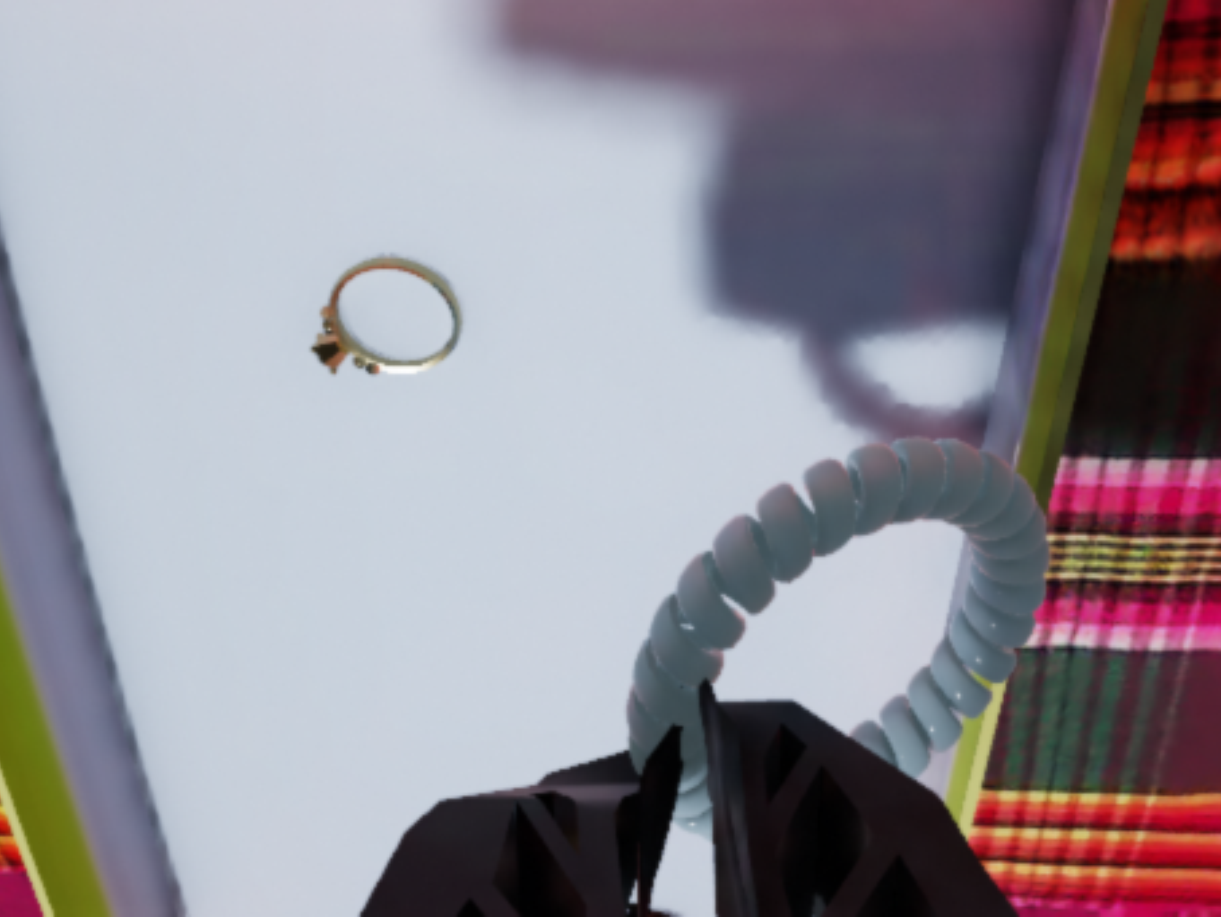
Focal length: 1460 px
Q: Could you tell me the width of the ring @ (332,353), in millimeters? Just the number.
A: 21
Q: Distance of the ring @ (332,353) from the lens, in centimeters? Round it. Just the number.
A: 22
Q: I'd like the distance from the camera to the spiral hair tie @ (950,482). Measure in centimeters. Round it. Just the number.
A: 15
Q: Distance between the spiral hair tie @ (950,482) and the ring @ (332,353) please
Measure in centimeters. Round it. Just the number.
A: 10
